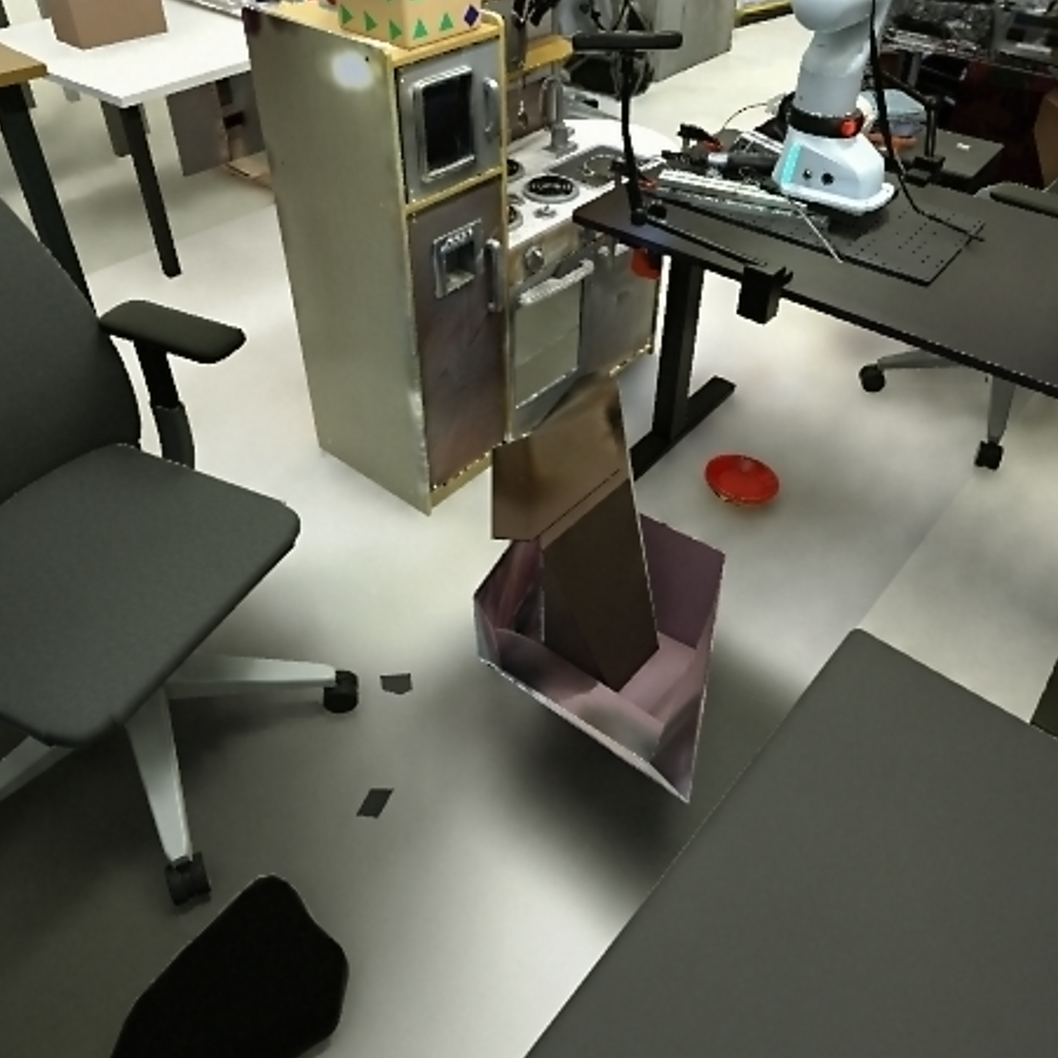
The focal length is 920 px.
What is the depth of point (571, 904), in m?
1.44
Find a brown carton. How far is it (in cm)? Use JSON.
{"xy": [575, 472], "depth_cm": 141.6}
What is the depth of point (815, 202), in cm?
167.4
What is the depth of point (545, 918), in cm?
142.2
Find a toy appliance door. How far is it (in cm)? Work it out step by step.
Pixel: (470, 118)
Edge pixels: (445, 51), (457, 184)
Apparent span = √((457 - 445)² + (184 - 51)²) = 134 px
Real span ≈ 23.8 cm
Depth = focal length × real span / apparent span = 920 × 23.8 / 134 = 163.4 cm
